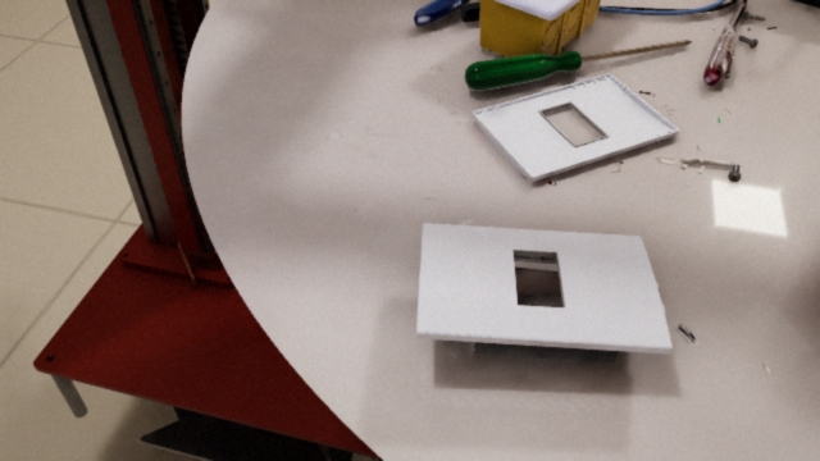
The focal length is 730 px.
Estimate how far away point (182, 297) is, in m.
1.069
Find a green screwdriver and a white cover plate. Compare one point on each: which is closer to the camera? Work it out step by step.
Green screwdriver: pixel (549, 64), depth: about 54.3 cm
White cover plate: pixel (454, 256), depth: about 37.6 cm
Depths: 37.6 < 54.3
Closer: white cover plate
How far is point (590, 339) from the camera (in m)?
0.339
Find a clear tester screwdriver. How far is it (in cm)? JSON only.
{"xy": [725, 58], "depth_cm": 55.5}
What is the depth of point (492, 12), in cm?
55.8
